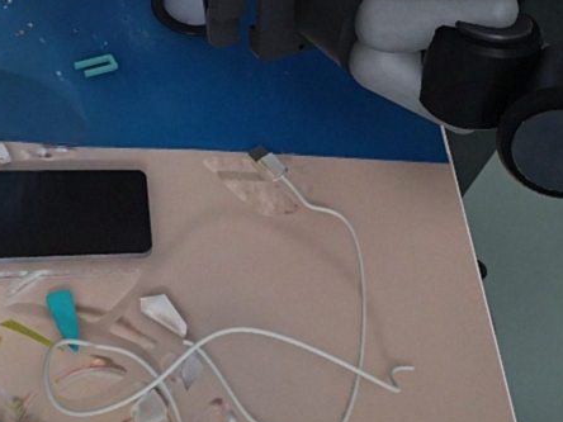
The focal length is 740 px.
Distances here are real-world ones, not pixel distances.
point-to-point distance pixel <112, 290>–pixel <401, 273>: 20.0 centimetres
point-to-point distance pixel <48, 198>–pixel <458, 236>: 29.4 centimetres
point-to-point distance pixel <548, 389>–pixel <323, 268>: 100.5 centimetres
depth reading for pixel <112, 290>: 47.0 centimetres
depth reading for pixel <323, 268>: 51.3 centimetres
